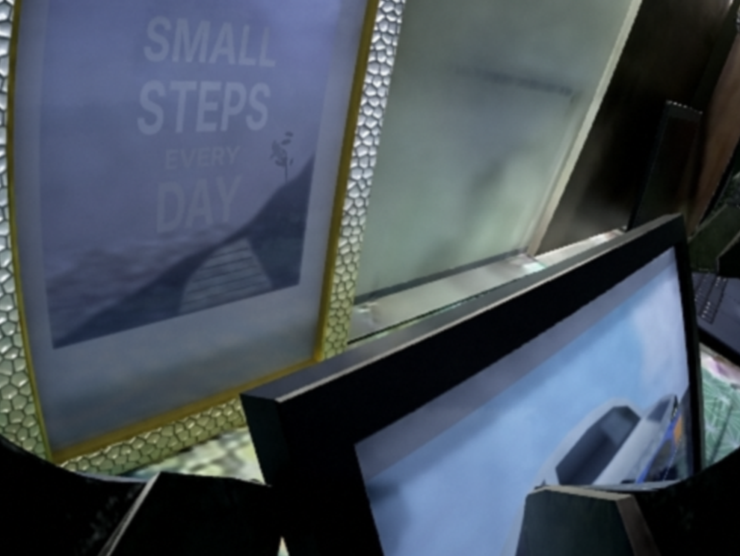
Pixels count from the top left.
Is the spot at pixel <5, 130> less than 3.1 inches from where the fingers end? No.
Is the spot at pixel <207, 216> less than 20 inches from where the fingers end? Yes.
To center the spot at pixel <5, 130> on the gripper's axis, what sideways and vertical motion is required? Left: 6.2 inches, up: 2.6 inches.
